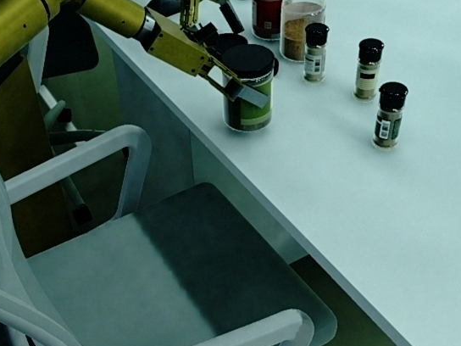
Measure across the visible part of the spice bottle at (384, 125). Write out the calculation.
Actual span ≈ 3.6 cm
Edge pixels: (375, 124), (399, 129)
Apparent span = √((399 − 375)² + (129 − 124)²) = 25 px
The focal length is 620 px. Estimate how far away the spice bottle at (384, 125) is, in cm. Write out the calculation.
Depth = focal length × actual span / apparent span = 620 × 3.6 / 25 = 89.3 cm
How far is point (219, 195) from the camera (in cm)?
132.1
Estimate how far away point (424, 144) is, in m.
0.992
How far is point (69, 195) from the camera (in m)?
1.945
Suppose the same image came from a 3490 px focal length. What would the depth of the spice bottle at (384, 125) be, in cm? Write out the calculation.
Depth = focal length × actual span / apparent span = 3490 × 3.6 / 25 = 502.6 cm
